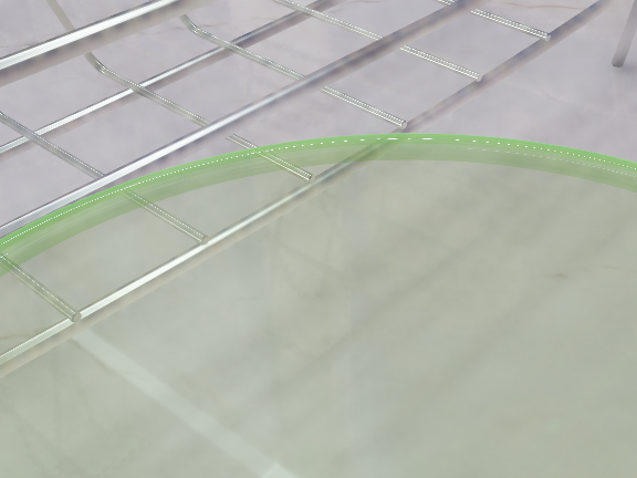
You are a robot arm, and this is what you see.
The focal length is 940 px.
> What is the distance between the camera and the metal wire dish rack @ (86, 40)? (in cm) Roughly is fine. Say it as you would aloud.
thirteen centimetres
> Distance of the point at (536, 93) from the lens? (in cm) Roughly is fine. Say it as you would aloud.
twenty-eight centimetres
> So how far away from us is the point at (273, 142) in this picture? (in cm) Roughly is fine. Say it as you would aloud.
twenty-seven centimetres
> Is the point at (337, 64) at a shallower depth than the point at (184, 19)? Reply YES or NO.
YES
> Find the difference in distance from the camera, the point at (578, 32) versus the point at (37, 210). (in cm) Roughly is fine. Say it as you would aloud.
seventeen centimetres
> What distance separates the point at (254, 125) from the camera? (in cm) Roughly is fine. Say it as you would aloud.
twenty-eight centimetres
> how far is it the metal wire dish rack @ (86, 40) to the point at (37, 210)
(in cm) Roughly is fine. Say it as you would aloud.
three centimetres
